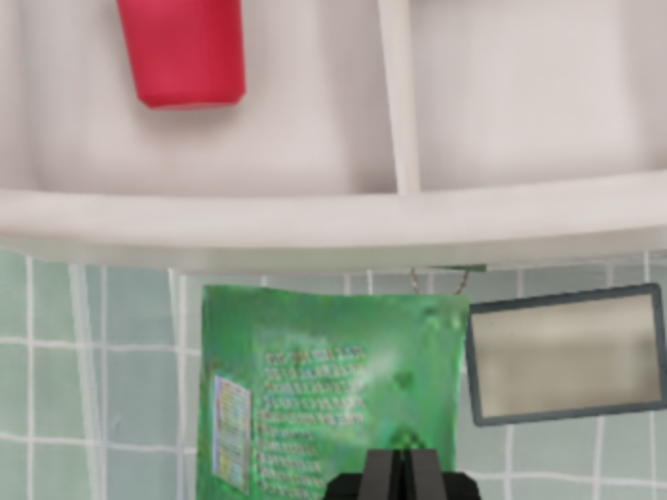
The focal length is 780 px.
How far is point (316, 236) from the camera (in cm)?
14.0
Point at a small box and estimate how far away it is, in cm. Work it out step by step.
Pixel: (515, 364)
Edges: (465, 364), (666, 345)
Apparent size = √((666 - 465)² + (364 - 345)²) = 202 px
Physical size ≈ 5.1 cm
Depth = focal length × physical size / apparent size = 780 × 5.1 / 202 = 19.7 cm
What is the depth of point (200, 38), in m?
0.14
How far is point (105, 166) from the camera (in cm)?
16.6
